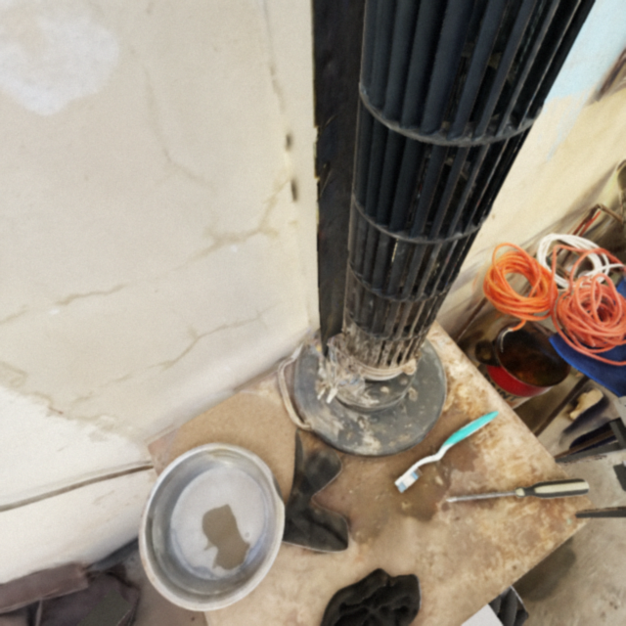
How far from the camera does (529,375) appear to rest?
1.29 m

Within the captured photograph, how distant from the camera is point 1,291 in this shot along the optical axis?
13.30 inches

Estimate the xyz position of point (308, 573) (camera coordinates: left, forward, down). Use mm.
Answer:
(6, 493, 332)

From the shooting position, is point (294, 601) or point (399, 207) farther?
point (294, 601)

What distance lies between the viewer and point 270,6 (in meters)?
0.28

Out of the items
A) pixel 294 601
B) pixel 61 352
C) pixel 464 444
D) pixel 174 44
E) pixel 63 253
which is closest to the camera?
pixel 174 44

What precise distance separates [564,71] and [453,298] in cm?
59.6

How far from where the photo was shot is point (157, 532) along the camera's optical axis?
0.51 meters

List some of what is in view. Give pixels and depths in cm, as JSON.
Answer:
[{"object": "metal bowl", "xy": [193, 544], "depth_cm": 51.6}, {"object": "black rag", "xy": [305, 520], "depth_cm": 50.4}, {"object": "white cord coil", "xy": [541, 257], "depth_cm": 90.7}, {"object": "red-orange cord coil", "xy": [568, 311], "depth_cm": 76.7}]

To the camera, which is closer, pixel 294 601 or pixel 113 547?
pixel 294 601

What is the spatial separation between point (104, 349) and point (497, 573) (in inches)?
21.85

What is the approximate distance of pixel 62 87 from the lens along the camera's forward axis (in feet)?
0.83

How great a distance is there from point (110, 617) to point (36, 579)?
751mm

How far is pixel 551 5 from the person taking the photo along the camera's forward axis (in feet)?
0.44

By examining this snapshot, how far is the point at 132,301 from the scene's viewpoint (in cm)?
43.0

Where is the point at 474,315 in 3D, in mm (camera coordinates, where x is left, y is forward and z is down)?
(-411, 982, 6)

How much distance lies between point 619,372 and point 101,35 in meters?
0.95

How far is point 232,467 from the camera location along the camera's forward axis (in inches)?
22.03
